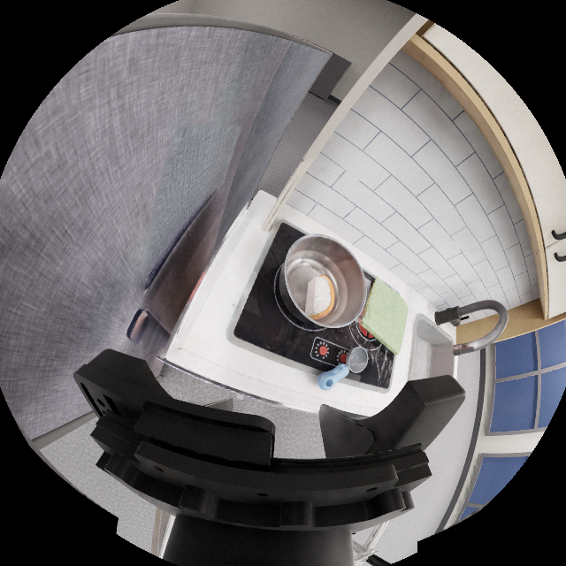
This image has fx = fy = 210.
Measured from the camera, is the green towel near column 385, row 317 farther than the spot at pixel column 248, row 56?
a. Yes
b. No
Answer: a.
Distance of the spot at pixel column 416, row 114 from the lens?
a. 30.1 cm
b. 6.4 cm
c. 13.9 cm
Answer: c.
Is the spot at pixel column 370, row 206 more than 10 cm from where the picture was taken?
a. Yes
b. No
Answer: a.
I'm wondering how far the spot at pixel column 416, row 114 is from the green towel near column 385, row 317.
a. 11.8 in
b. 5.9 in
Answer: a.
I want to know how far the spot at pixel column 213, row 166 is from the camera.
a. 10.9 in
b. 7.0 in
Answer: a.
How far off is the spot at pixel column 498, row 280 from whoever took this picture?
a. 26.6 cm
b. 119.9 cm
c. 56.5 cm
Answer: a.
